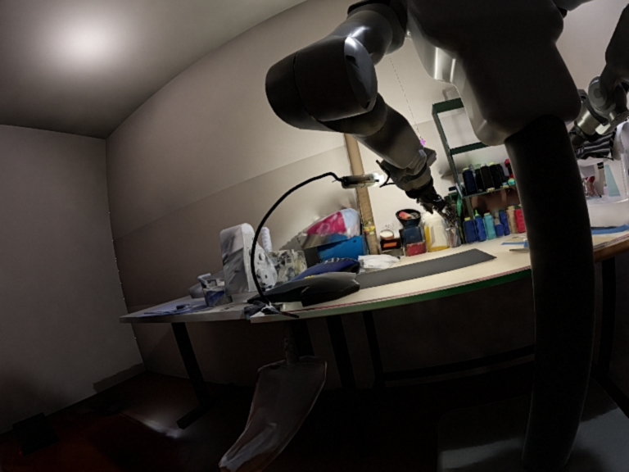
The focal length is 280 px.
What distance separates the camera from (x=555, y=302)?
0.328 m

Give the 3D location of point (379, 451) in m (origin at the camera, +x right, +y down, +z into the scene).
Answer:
(0.265, 0.879, 0.871)

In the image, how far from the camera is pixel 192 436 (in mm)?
1147

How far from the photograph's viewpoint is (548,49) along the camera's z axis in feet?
0.893

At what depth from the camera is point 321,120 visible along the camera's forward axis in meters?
0.295

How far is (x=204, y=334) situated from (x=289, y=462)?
1.202 meters

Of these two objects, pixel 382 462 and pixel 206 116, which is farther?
pixel 206 116

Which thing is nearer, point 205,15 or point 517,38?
point 517,38

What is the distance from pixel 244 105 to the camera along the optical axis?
5.260ft

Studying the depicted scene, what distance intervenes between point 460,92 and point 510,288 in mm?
1114

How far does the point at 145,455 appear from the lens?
938 millimetres

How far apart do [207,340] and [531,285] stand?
6.836 ft

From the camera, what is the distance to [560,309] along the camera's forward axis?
12.57 inches

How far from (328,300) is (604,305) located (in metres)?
0.943

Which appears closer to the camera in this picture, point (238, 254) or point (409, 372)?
point (238, 254)

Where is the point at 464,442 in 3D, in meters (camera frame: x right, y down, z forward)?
(0.411, 0.565, 0.532)

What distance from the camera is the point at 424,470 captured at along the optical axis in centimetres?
69.1

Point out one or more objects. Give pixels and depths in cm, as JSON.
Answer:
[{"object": "brown cardboard roll", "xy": [364, 201], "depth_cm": 130.8}, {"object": "black rectangular sheet", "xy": [454, 264], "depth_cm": 75.3}, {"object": "light grey machine", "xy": [237, 276], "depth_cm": 101.7}]
